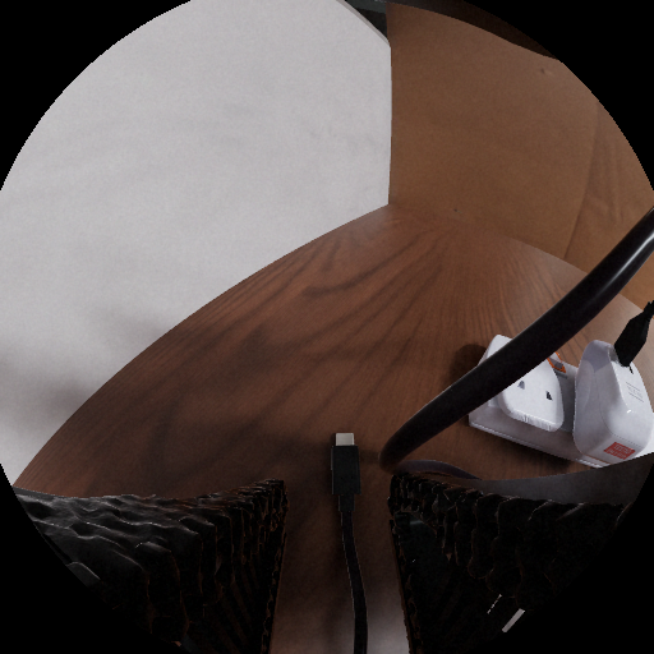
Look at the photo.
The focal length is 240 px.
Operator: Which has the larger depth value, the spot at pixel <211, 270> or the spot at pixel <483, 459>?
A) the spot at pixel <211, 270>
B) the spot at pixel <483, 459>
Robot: A
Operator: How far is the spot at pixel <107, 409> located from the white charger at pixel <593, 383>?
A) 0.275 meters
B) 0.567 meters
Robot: A
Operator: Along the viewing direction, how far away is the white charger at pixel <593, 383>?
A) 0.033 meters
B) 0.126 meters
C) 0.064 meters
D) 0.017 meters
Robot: C
